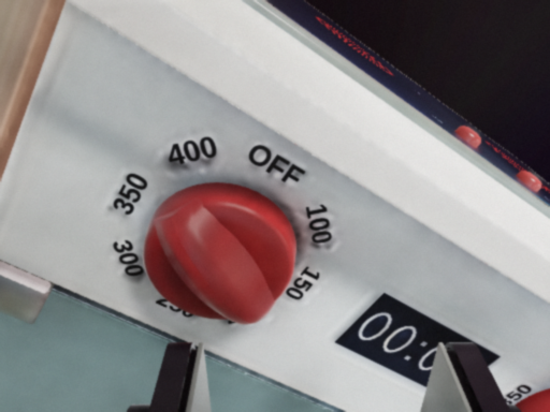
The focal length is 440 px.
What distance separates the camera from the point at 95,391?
5.77 inches

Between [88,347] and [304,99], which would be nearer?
[304,99]

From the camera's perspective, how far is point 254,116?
8.1 centimetres

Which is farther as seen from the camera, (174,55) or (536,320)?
(536,320)

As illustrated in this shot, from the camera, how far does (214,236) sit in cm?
10.0

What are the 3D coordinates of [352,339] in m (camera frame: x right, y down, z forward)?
(0.024, 0.041, 0.134)

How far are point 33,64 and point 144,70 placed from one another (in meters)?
0.025

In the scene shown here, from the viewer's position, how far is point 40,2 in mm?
85

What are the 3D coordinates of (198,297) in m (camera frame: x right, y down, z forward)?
(-0.020, 0.024, 0.113)

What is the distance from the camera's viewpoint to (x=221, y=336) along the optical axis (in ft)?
0.438

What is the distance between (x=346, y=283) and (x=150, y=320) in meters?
0.059

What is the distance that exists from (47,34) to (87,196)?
0.038 meters

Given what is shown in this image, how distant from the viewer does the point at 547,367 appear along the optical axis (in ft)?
0.461

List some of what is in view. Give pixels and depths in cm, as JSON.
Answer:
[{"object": "red stove knob", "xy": [223, 277], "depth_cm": 10.1}]

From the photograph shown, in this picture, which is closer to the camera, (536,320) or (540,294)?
(540,294)

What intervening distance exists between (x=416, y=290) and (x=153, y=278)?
0.073 meters

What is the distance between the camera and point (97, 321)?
130 mm

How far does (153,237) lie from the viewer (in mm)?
105
